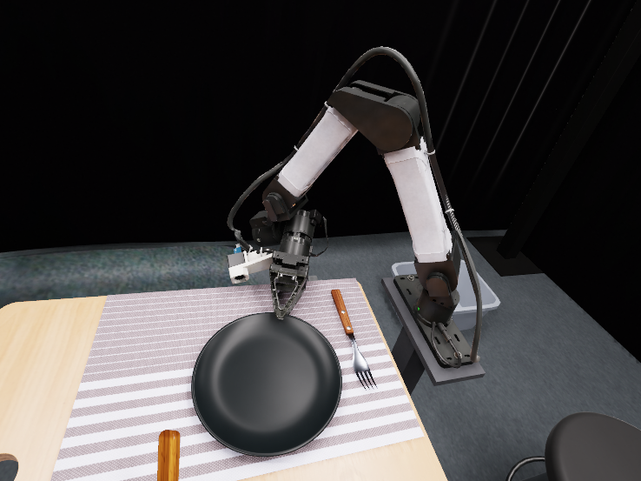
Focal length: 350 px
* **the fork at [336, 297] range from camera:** 26.5in
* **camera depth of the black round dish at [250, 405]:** 19.8in
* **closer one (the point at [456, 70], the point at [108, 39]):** the point at [108, 39]
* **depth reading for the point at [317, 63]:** 43.0in
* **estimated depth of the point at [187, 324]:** 23.2in
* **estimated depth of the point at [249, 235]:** 60.5in
